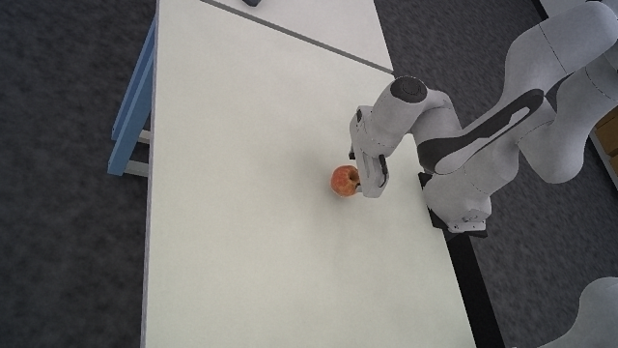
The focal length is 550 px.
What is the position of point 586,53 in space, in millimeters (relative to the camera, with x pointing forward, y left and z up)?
(966, -489, 212)

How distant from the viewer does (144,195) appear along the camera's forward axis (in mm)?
1938

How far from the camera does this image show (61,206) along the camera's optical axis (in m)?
1.75

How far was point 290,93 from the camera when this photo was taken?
1431 millimetres

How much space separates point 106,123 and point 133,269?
1.905 ft

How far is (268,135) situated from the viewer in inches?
51.19

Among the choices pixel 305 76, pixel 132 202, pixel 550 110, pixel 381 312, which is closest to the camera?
pixel 381 312

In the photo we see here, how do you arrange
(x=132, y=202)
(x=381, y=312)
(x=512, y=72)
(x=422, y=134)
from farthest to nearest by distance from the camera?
1. (x=132, y=202)
2. (x=381, y=312)
3. (x=422, y=134)
4. (x=512, y=72)

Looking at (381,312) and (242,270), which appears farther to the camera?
(381,312)

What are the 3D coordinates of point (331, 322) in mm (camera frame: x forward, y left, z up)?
(1105, -46, -299)

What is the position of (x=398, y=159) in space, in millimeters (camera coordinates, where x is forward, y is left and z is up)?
(1532, -250, 42)

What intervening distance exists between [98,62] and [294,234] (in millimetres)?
1379

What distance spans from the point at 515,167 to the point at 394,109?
1.550 ft

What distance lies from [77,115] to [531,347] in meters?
2.27

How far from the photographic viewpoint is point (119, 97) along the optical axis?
2114 millimetres

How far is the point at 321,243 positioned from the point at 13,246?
983mm

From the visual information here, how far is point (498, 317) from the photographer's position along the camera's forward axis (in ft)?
8.61

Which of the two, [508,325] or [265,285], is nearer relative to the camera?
[265,285]

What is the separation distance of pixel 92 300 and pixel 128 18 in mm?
1281

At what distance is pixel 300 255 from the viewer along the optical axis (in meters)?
1.16

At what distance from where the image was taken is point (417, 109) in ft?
3.46

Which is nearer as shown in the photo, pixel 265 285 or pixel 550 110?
pixel 265 285

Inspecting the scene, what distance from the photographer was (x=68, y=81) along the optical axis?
2.02 metres
